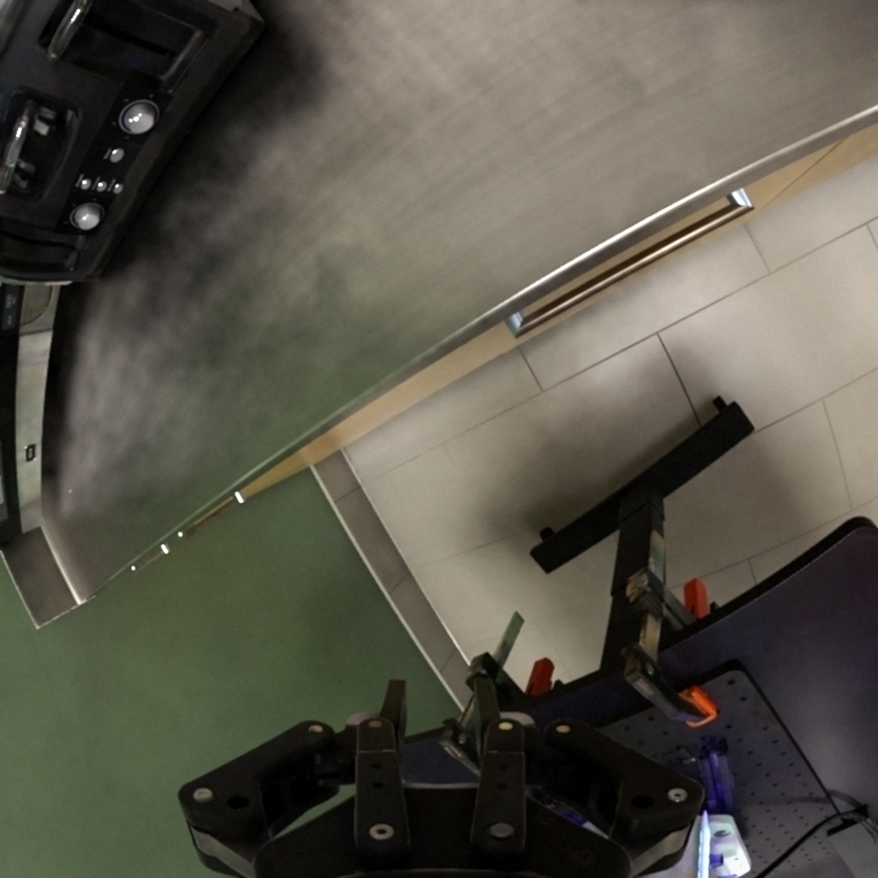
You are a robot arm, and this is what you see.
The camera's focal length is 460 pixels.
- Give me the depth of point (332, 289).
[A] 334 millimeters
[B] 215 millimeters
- [B] 215 millimeters
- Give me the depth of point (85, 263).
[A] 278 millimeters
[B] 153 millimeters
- [A] 278 millimeters
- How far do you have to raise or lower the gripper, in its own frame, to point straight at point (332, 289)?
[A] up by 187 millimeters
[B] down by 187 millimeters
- [A] up by 187 millimeters
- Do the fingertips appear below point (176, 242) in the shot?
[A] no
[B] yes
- [B] yes
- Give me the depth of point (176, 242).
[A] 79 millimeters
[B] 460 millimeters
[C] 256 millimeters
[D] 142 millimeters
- [C] 256 millimeters
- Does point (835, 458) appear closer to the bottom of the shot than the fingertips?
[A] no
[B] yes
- [A] no
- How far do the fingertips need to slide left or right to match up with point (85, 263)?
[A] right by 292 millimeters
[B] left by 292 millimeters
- [B] left by 292 millimeters
